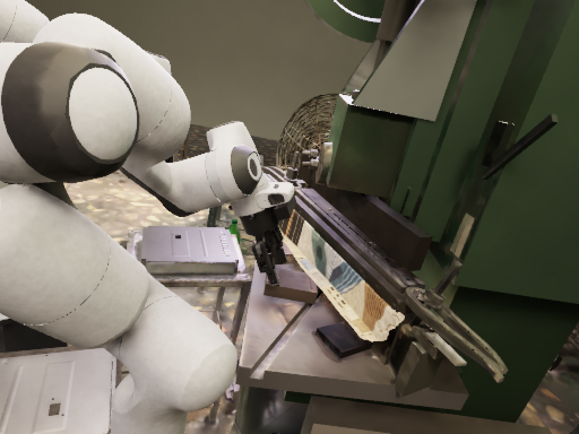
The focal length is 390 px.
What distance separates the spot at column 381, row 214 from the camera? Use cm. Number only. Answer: 77.1
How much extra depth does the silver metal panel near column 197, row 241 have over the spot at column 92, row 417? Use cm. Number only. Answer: 55.7
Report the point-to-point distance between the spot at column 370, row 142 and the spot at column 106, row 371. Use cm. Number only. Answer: 77.3
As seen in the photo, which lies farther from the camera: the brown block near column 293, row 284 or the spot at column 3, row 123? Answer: brown block near column 293, row 284
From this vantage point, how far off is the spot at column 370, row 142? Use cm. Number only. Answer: 75.5
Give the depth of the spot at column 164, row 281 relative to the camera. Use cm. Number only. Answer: 120.4
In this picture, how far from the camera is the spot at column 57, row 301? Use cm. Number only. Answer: 33.4
